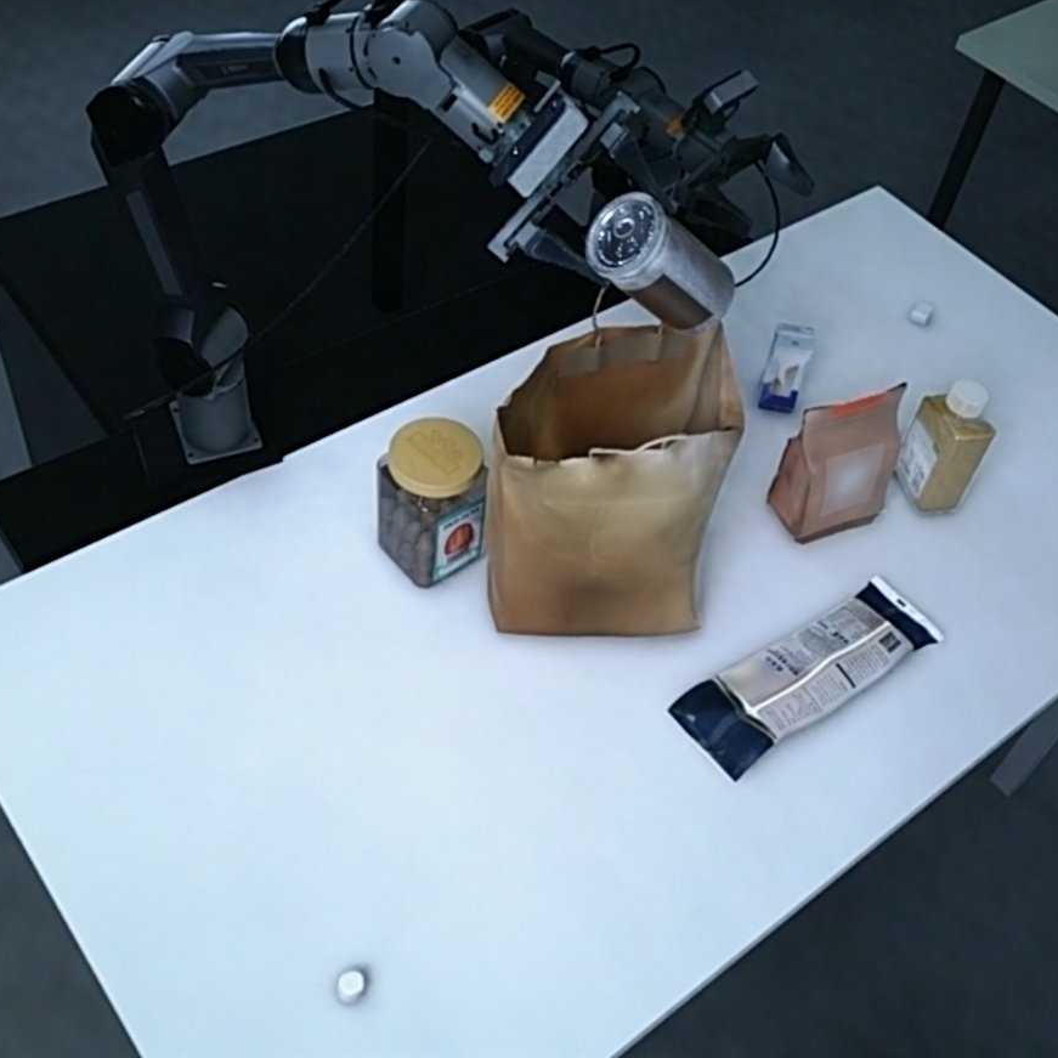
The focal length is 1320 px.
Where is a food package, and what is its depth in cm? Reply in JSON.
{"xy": [864, 637], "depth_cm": 134.3}
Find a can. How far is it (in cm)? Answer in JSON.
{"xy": [669, 269], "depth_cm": 104.7}
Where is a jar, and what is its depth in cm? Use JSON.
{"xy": [420, 535], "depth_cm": 127.8}
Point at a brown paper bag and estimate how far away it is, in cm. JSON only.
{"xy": [564, 471], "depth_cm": 114.1}
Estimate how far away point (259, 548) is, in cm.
136.1
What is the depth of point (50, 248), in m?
1.715
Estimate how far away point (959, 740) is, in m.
1.304
